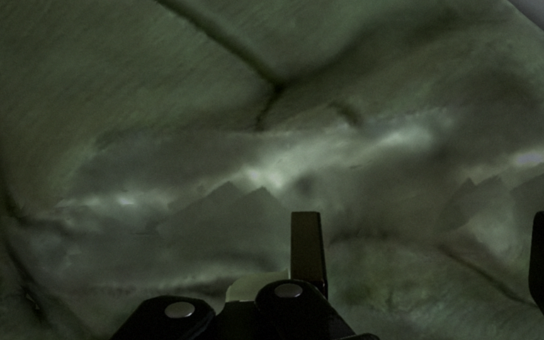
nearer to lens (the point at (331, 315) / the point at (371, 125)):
point at (331, 315)
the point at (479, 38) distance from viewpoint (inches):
9
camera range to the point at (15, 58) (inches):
9
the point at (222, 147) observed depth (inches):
9
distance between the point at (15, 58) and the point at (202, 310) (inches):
6
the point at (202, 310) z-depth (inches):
5
